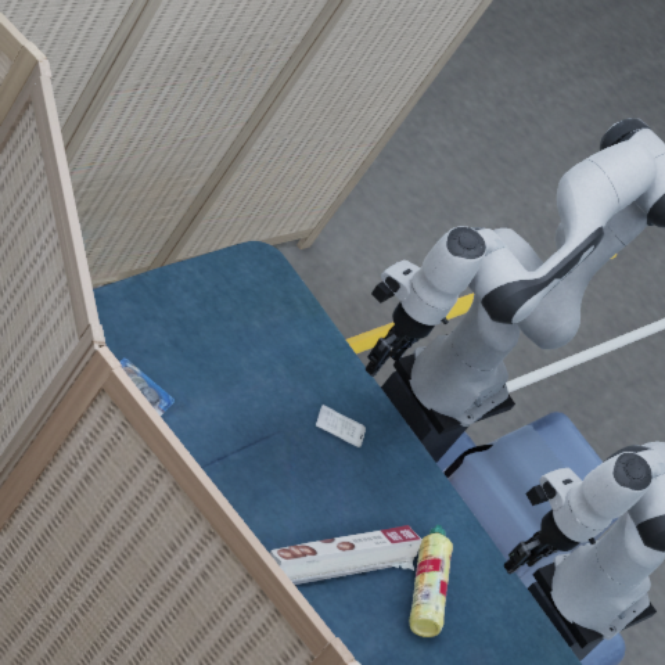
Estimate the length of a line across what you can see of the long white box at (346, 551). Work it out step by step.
Real size: about 7.0 cm
Edge pixels: (344, 536), (351, 574)
Apparent size = sqrt((351 - 344)^2 + (574 - 536)^2) = 39 px
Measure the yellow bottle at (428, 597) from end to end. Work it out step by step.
Real size: about 20.1 cm
Edge pixels: (424, 637), (437, 533)
Apparent size = sqrt((437 - 424)^2 + (637 - 533)^2) = 105 px
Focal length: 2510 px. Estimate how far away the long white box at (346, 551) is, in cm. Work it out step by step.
Depth = focal length * real size / apparent size = 2510 * 7.0 / 39 = 450.5 cm
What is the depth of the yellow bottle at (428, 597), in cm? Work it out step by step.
Depth = focal length * real size / apparent size = 2510 * 20.1 / 105 = 480.5 cm
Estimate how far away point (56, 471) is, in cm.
336.1
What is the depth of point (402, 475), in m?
4.742
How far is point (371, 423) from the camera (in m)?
4.784
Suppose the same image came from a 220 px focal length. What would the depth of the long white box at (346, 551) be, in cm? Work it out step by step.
Depth = focal length * real size / apparent size = 220 * 7.0 / 39 = 39.5 cm
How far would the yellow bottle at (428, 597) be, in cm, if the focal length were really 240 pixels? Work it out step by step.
Depth = focal length * real size / apparent size = 240 * 20.1 / 105 = 45.9 cm
